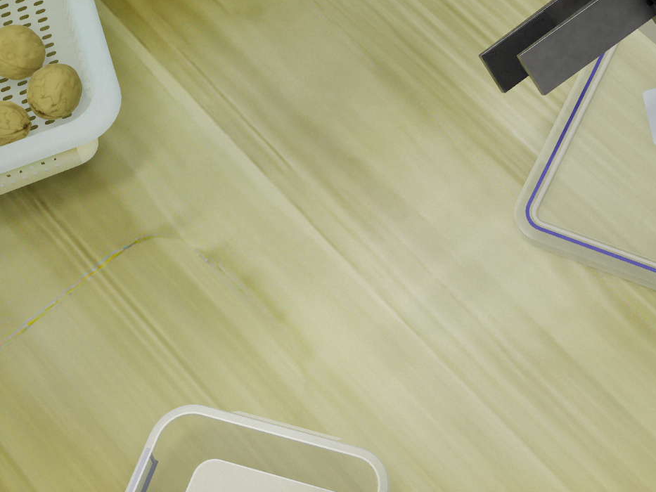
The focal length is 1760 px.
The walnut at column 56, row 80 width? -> Around 36 millimeters.
